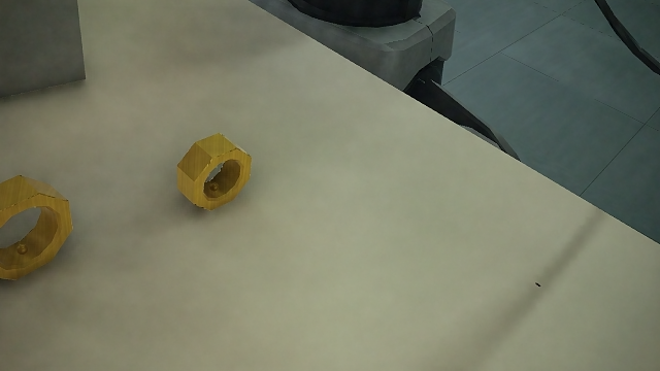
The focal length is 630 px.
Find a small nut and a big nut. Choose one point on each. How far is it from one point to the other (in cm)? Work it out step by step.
Small nut: at (235, 158), depth ≈ 20.6 cm
Big nut: at (23, 250), depth ≈ 18.1 cm
Offset in the image plane ≈ 6.3 cm
Depth offset = 20.6 - 18.1 = 2.5 cm
Total distance = √(offset in the image plane² + depth offset²) = √(6.3² + 2.5²) = 6.8 cm
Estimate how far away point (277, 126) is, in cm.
25.6
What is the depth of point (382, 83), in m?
0.293
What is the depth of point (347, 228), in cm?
21.7
